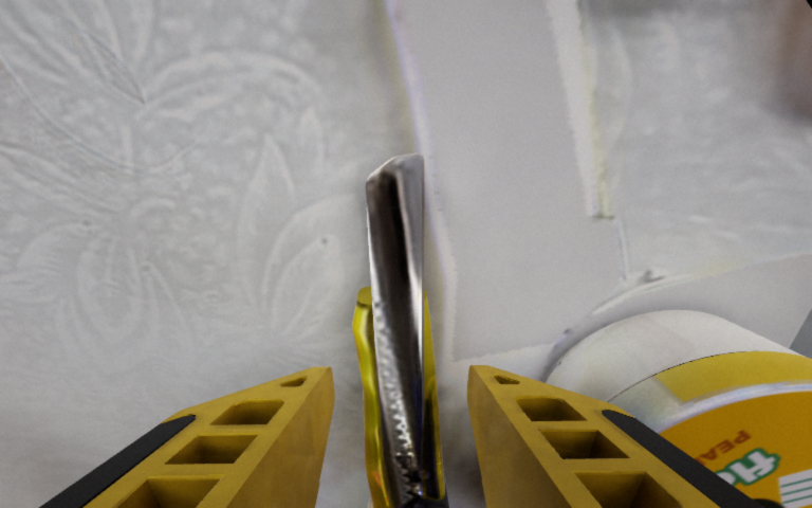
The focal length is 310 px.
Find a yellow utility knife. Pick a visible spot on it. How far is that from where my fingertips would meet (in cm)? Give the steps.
Where the fingertips would meet: pixel (400, 380), depth ≈ 9.4 cm
Yellow utility knife: pixel (402, 351), depth ≈ 9.1 cm
Forward = object depth − fingertip depth = 9.1 − 9.4 = -0.3 cm
Right of the fingertips ≈ 0.0 cm
Down from the fingertips ≈ -1.0 cm
Total distance = √(forward² + right² + down²) = √((-0.3)² + 0.0² + (-1.0)²) = 1.0 cm
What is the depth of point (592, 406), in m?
0.065
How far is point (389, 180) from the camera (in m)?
0.074
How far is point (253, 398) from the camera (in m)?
0.070
